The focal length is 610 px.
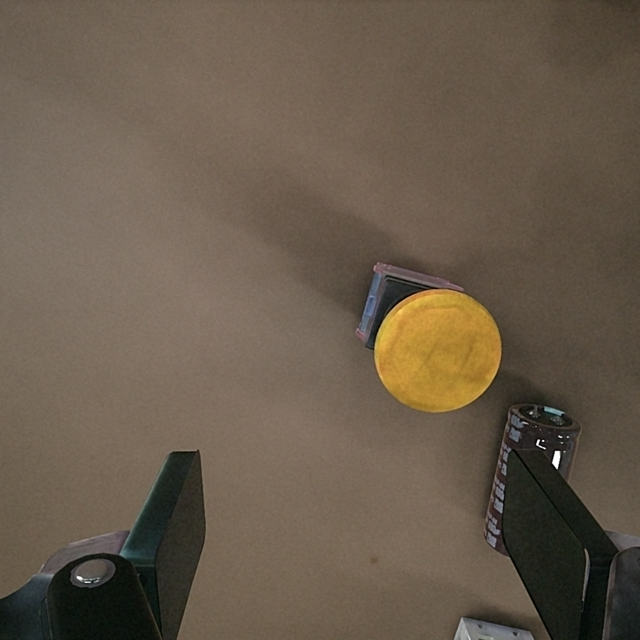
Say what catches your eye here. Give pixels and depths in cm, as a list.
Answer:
- yellow button (442,333): 18.1 cm

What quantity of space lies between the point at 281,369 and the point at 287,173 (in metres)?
0.083

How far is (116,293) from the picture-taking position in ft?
0.848

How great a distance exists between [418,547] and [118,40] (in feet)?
0.832

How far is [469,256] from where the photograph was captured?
0.838 ft

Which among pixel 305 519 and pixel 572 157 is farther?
pixel 305 519

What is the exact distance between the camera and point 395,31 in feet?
0.773

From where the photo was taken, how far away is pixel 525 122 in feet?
0.798

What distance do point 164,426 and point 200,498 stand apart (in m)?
0.151

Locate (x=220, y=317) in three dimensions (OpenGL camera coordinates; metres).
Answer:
(-0.042, 0.001, -0.261)

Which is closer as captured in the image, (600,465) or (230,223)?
(230,223)

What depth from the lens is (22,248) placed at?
25.4 centimetres

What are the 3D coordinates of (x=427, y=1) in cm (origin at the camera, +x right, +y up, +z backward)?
(4.1, 12.2, -23.3)

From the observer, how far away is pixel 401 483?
0.915 ft

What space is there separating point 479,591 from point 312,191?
20.4 cm

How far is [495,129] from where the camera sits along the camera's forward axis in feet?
0.800

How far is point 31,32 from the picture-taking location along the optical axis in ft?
0.771
